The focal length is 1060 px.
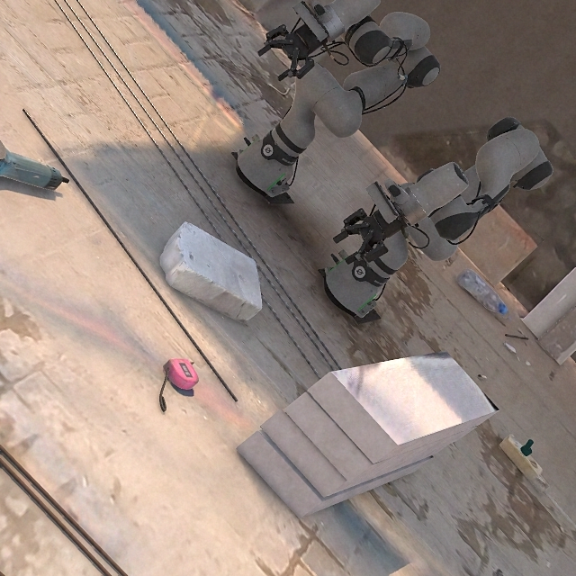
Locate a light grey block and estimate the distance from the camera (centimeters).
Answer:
[220,289], 260.3 centimeters

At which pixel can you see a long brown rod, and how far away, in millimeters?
[107, 574], 1808 millimeters

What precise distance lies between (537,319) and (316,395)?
231.6cm

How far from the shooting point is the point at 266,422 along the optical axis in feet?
7.508

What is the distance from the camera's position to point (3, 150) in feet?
7.576

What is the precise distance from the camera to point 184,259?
2553 mm

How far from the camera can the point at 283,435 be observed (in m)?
2.284

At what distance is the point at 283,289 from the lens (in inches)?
117.63

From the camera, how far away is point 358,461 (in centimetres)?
223.3

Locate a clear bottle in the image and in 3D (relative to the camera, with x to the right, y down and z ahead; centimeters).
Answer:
(464, 275), at (67.6, -4.6, 405.3)

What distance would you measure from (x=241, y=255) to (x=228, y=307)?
194mm

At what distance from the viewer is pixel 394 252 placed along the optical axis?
3039 millimetres

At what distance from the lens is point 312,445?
226.6cm

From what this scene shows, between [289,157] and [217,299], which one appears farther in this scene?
[289,157]

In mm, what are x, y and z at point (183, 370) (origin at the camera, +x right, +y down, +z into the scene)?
(-230, 180, 2324)

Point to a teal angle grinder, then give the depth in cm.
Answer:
(8, 161), 232.3 cm

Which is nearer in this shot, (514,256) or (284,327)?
(284,327)

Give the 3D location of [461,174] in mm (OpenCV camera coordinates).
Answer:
(422, -278, 2587)

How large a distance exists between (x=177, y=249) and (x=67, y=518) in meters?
0.894

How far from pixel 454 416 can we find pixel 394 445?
33.2 centimetres

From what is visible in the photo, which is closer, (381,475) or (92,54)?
(381,475)
